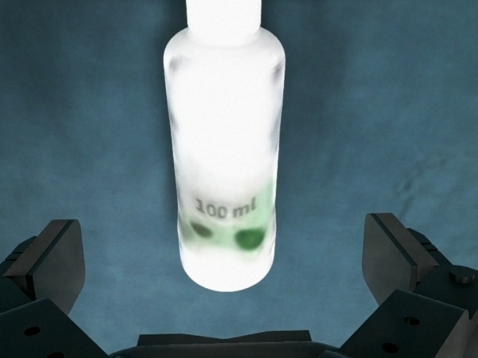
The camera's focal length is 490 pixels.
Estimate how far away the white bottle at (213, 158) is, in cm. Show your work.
Actual size ~ 3.5 cm
Endpoints: (173, 159), (278, 158)
Apparent size = sqrt((278 - 173)**2 + (159 - 158)**2) = 105 px
Distance = focal length * actual size / apparent size = 490 * 3.5 / 105 = 16.3 cm
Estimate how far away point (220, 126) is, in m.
0.143
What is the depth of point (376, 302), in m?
0.257
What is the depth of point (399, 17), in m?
0.163
